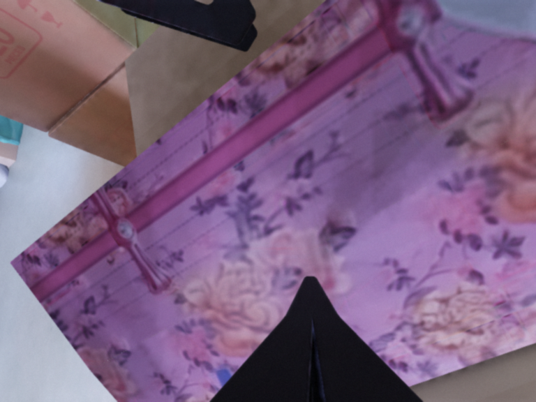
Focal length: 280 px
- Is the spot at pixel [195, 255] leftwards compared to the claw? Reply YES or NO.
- YES
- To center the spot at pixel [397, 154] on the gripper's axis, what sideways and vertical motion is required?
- 3.3 cm right / 5.2 cm up
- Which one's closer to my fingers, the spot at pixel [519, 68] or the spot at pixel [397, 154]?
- the spot at pixel [397, 154]
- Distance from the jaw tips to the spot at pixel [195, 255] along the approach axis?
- around 2.0 cm
